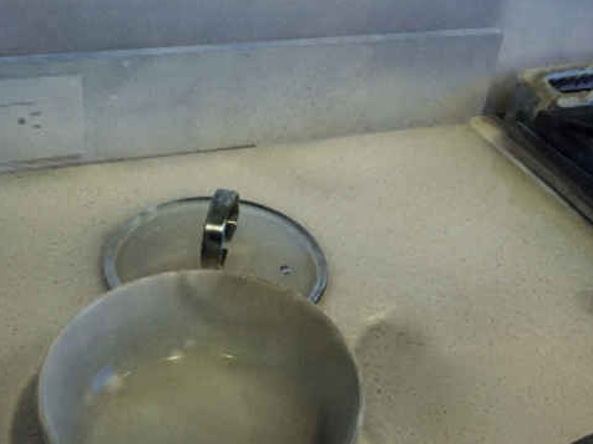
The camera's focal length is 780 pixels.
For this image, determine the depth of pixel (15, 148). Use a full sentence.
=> From the lens, pixel (15, 148) is about 0.672 meters away.
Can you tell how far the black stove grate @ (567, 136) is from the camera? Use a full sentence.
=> The black stove grate @ (567, 136) appears at a camera distance of 0.766 meters.
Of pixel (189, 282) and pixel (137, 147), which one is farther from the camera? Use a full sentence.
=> Comparing pixel (137, 147) with pixel (189, 282), the object at greater depth is pixel (137, 147).
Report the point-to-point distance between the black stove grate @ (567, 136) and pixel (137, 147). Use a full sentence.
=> A string stretched from the black stove grate @ (567, 136) to pixel (137, 147) would measure 0.412 meters.
